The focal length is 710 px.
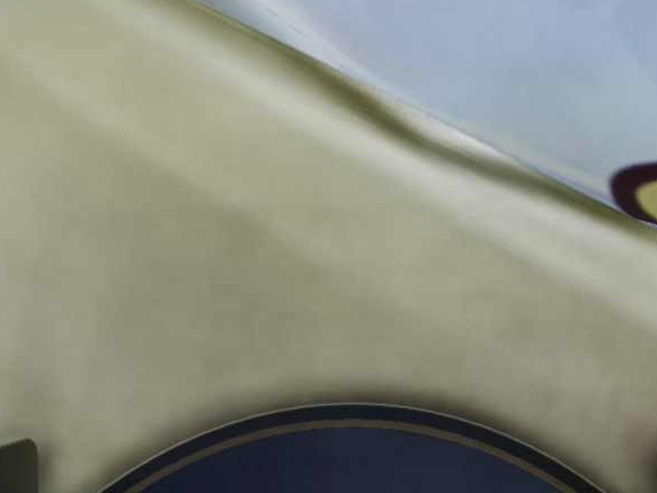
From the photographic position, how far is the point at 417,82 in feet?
0.404

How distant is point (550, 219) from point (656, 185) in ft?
0.058

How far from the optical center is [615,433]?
10.4 centimetres

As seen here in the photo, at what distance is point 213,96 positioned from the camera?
0.132 meters

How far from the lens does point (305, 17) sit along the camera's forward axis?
131 millimetres

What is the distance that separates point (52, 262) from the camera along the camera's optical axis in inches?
4.80

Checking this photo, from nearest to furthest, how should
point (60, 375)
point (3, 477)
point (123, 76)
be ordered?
point (3, 477) < point (60, 375) < point (123, 76)

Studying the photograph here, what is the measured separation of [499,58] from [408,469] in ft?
0.197

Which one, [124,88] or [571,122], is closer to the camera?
[571,122]

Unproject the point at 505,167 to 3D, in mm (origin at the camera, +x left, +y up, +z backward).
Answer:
(-31, 14, -122)

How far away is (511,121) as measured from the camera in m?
0.116

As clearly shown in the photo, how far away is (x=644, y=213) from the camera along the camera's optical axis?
0.116 m

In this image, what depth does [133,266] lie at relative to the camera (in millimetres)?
120

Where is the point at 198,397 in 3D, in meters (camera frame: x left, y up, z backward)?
(0.019, -0.023, -0.111)

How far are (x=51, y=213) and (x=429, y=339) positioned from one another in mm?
67

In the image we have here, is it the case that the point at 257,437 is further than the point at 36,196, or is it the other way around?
the point at 36,196

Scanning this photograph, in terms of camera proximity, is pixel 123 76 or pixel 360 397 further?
pixel 123 76

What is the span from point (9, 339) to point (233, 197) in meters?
0.041

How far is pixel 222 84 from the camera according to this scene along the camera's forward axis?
133 millimetres

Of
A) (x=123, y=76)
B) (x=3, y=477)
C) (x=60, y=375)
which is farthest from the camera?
(x=123, y=76)

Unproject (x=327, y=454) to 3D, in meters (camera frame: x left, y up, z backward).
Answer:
(0.000, -0.029, -0.101)

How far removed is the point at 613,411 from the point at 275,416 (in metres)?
0.050
